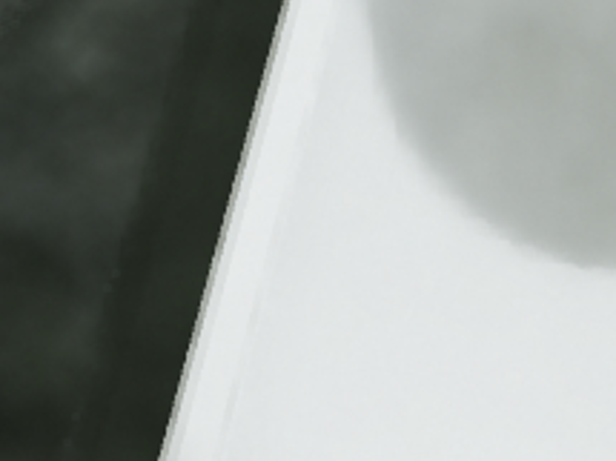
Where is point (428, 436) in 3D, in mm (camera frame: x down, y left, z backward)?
(42, -24, -353)

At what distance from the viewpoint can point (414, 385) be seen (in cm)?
35.5

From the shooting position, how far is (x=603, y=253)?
37.5 centimetres

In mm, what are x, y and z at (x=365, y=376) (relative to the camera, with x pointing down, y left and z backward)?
(30, -12, -352)

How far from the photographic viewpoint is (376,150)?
14.33 inches

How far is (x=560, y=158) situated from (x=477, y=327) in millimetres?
43

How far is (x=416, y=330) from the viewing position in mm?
358

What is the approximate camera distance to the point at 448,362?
358 mm

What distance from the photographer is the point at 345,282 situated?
35.5 cm

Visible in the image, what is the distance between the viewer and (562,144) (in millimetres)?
378

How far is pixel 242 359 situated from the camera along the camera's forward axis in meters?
0.29

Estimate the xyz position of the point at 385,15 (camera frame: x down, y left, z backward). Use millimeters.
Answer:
(-46, -16, -372)

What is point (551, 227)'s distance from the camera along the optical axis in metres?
0.37
